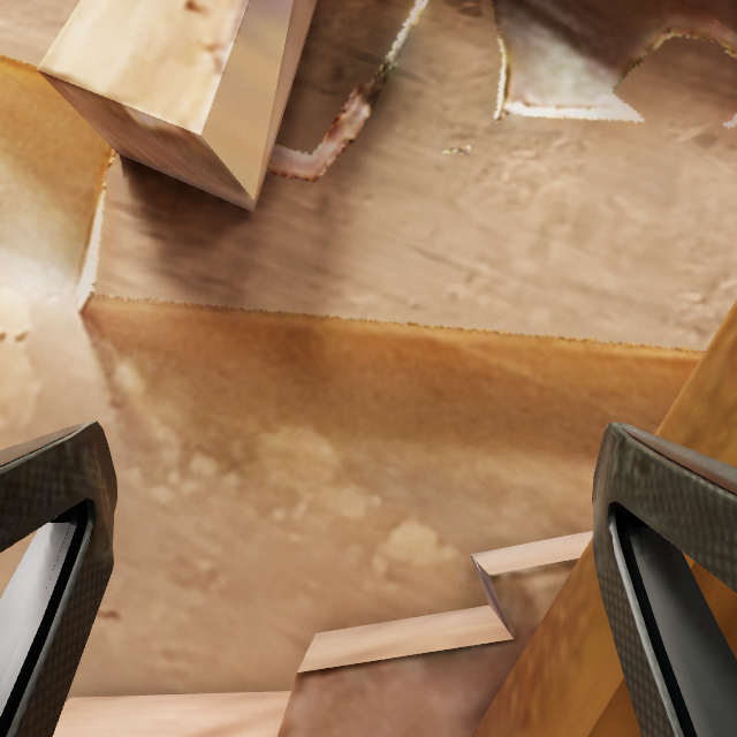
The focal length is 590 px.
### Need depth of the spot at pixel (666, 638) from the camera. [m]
0.072 m, roughly.

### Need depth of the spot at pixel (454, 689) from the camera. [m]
0.150 m, roughly.

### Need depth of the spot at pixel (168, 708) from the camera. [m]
0.177 m, roughly.

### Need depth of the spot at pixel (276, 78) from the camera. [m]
0.190 m, roughly.

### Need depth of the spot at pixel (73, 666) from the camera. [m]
0.077 m, roughly.

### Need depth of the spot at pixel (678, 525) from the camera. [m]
0.065 m, roughly.

